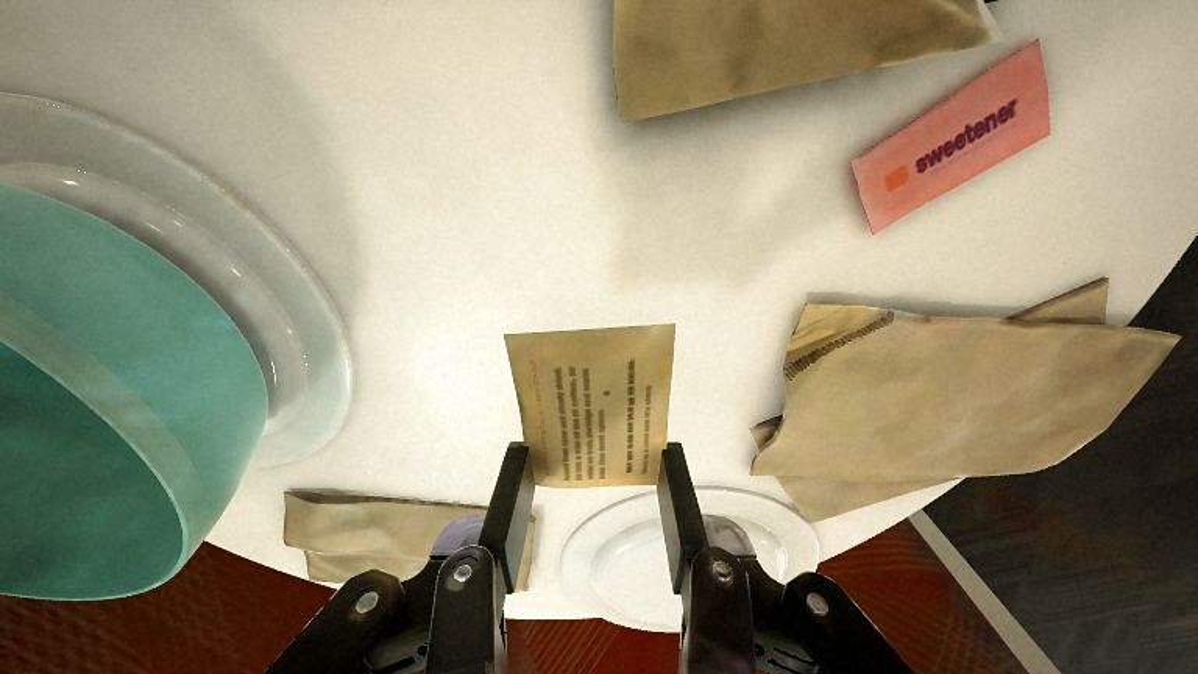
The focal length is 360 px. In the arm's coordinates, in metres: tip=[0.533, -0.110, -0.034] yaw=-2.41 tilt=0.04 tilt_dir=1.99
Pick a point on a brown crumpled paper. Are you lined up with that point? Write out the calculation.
Brown crumpled paper: pixel (952, 400)
Where the gripper would land: (597, 358)
Offset right in the image: about 0.173 m
Offset up in the image: about -0.013 m
Image right, in the arm's axes = (cos(yaw), sin(yaw)) = (cos(-2.41), sin(-2.41)) = (-0.744, -0.668)
Image up, in the arm's axes = (-sin(yaw), cos(yaw)) = (0.668, -0.744)
Move = offset right * image right + offset up * image up = 0.173 * (-0.744, -0.668) + (-0.013) * (0.668, -0.744) = (-0.137, -0.106) m
Goal = tip + move = (0.533, -0.110) + (-0.137, -0.106) = (0.396, -0.216) m
Length of the move = sqrt((-0.137)^2 + (-0.106)^2) = 0.173 m
Lined up (within 0.02 m)? 0.173 >= 0.02, so no
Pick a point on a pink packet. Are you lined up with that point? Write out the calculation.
Pink packet: pixel (914, 177)
Where the gripper would land: (597, 358)
Offset right in the image: about 0.119 m
Offset up in the image: about 0.086 m
Image right, in the arm's axes = (cos(yaw), sin(yaw)) = (cos(-2.41), sin(-2.41)) = (-0.744, -0.668)
Image up, in the arm's axes = (-sin(yaw), cos(yaw)) = (0.668, -0.744)
Move = offset right * image right + offset up * image up = 0.119 * (-0.744, -0.668) + 0.086 * (0.668, -0.744) = (-0.031, -0.143) m
Goal = tip + move = (0.533, -0.110) + (-0.031, -0.143) = (0.502, -0.253) m
Length of the move = sqrt((-0.031)^2 + (-0.143)^2) = 0.146 m
Lined up (within 0.02 m)? 0.146 >= 0.02, so no
